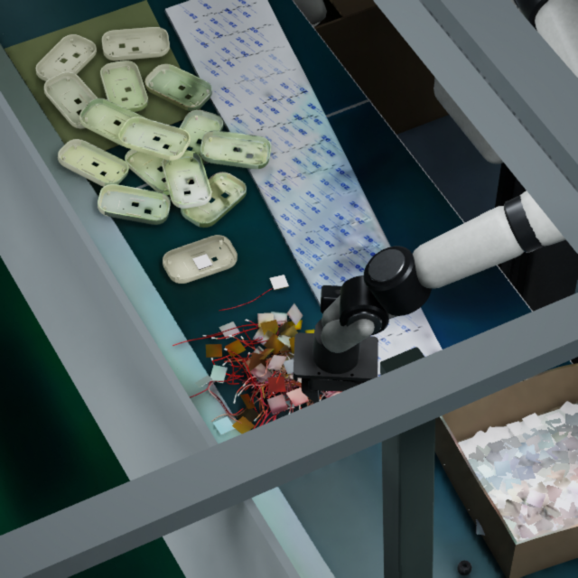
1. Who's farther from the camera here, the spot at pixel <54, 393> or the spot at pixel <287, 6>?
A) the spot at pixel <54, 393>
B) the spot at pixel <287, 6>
B
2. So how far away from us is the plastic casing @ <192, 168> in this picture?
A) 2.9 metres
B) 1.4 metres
A
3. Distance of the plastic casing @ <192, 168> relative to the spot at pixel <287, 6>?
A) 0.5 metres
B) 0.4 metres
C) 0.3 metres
B
